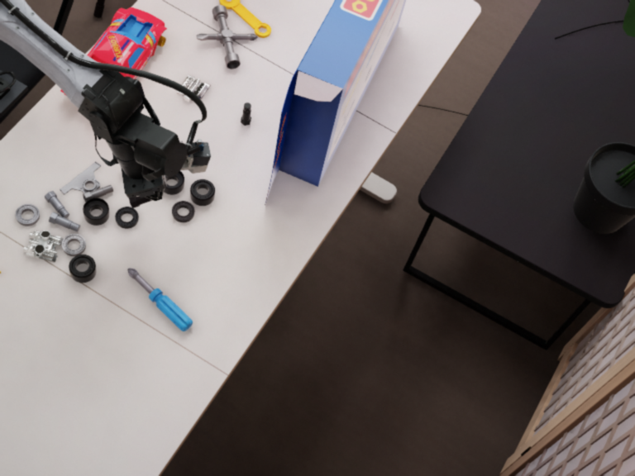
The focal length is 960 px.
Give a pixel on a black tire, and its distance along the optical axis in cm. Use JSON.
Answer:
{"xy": [202, 200], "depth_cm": 174.2}

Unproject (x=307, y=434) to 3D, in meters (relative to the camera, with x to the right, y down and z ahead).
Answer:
(-0.025, 0.479, 2.351)

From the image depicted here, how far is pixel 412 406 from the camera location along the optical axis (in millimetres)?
2421

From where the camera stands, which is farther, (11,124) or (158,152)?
(11,124)

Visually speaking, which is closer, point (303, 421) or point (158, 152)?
point (158, 152)

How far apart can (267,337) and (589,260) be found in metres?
0.816

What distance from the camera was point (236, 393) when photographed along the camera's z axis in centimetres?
237.6

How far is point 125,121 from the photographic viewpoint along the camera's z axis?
145.8 cm

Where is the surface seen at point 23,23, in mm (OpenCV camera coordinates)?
(-421, -308, 1382)

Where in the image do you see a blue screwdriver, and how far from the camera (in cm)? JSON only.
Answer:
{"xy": [169, 311], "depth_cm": 163.1}

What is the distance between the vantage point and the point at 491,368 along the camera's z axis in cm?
249.6

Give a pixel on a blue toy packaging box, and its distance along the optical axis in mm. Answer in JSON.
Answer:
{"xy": [312, 118], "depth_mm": 1642}

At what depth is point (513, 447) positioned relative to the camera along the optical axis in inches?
94.65

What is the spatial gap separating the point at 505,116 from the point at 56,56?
1265 mm

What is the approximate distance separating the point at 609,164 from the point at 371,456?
891mm

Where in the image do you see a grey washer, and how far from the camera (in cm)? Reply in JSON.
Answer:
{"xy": [65, 249], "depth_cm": 167.7}

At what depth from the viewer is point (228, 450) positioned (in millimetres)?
2307

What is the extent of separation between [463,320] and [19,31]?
4.974 ft

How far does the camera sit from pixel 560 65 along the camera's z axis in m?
2.442

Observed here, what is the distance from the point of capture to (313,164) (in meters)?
1.757

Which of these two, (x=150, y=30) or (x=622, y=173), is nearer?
(x=150, y=30)
